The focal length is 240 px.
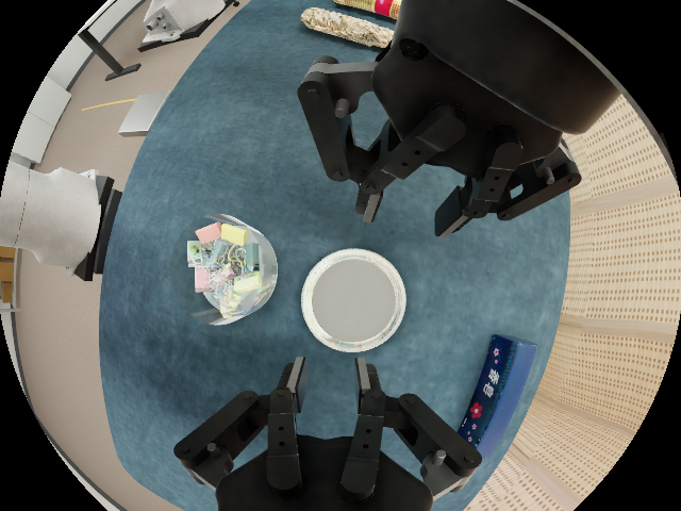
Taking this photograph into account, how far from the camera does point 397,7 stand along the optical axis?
23.9 cm

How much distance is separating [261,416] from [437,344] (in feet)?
0.676

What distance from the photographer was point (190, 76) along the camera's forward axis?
0.856 feet

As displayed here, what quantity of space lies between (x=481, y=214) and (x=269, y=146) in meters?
0.237

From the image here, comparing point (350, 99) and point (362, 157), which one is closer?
point (350, 99)

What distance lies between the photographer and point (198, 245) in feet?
0.677

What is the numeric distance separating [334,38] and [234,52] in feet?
0.548

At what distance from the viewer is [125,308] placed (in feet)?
0.765

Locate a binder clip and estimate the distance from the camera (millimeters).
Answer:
[219,277], 200 millimeters

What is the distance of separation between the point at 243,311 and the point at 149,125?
1.312ft

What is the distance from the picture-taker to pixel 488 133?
7.0 centimetres

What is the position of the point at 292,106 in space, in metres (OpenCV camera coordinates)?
(-0.062, -0.189, 0.258)

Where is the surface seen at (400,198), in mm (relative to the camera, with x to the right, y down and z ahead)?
(66, -63, 252)

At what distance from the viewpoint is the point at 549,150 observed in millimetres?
65

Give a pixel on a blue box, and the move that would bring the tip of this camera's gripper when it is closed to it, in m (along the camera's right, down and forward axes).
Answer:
(507, 355), offset (0.192, 0.029, 0.051)

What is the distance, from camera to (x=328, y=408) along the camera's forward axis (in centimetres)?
23.3

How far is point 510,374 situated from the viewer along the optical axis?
190 millimetres

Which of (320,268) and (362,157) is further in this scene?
(320,268)

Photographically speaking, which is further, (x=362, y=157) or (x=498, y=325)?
(x=498, y=325)
